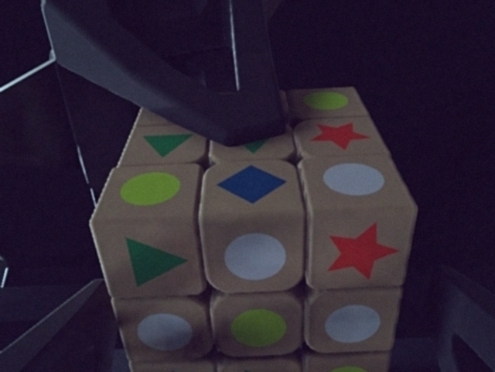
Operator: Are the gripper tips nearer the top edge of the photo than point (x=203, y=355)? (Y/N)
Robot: Y.
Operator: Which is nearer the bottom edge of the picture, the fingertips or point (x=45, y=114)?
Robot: The fingertips.
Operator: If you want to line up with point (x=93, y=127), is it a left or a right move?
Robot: Left.
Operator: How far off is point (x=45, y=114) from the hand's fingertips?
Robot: 120 mm.
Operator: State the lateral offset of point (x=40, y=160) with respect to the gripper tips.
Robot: 87 mm left.
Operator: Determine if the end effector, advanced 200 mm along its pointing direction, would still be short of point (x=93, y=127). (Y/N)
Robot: N.
